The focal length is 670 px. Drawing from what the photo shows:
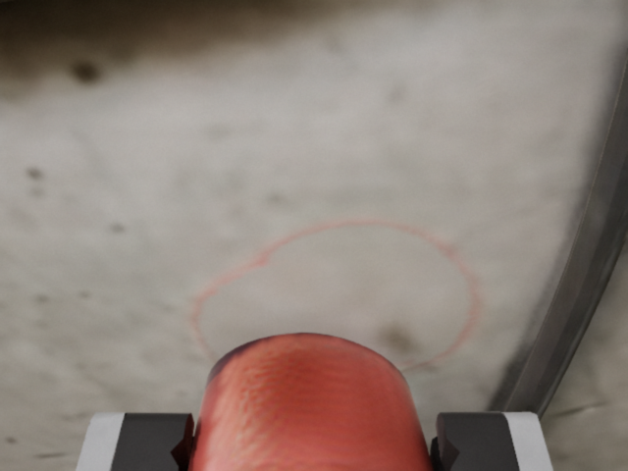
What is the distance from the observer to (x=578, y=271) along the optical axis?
0.117 metres

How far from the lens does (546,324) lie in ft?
0.424

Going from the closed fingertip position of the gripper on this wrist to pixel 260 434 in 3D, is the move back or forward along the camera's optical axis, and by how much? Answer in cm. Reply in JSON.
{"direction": "back", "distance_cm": 1.8}

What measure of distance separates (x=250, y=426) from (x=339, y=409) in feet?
0.041

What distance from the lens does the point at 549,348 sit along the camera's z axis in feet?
0.425

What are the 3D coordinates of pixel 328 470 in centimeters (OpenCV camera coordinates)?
(0.2, 3.0, 8.6)

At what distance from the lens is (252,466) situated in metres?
0.089

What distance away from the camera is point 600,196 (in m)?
0.106

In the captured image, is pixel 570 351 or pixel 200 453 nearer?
pixel 200 453

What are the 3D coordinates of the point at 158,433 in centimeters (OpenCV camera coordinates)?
(-2.3, 2.9, 9.9)

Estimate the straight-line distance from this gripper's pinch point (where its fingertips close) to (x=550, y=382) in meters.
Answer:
0.053

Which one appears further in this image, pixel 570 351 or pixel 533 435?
pixel 570 351

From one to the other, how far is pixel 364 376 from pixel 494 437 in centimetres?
2.1

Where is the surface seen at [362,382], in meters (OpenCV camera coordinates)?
(0.007, 0.022, 0.100)

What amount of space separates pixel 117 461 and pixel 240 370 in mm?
22

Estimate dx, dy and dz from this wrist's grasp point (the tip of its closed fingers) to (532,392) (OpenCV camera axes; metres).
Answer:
(0.045, 0.001, 0.028)

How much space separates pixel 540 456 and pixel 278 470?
0.125ft

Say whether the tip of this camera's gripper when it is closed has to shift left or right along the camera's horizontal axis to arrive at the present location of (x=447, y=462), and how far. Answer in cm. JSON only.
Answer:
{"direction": "right", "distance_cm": 2.0}

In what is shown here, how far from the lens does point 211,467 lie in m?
0.093

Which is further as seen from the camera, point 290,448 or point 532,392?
point 532,392

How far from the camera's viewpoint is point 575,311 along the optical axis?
12.1 centimetres

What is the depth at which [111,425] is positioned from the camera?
3.93 inches

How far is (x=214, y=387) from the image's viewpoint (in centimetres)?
10.6
